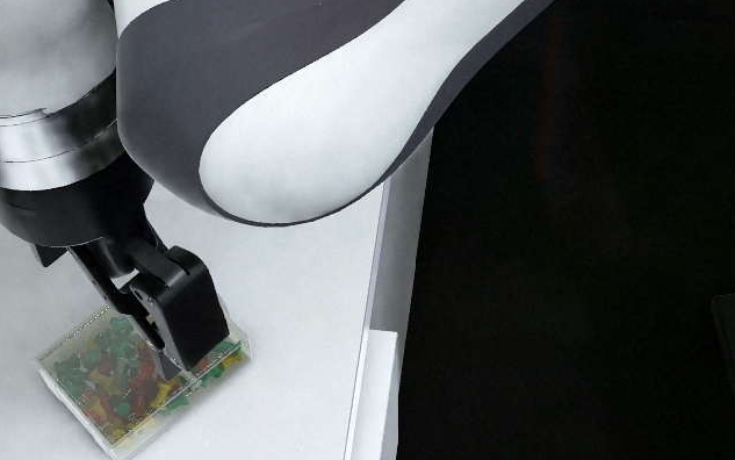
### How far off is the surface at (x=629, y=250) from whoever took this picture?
Around 1.87 metres

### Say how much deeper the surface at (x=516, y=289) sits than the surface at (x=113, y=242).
Around 1.17 metres

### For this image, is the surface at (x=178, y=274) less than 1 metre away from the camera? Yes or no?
Yes

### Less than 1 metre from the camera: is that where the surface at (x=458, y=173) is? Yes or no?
No

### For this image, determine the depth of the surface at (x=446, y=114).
Around 1.97 metres

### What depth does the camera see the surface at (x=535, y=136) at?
Around 1.95 metres

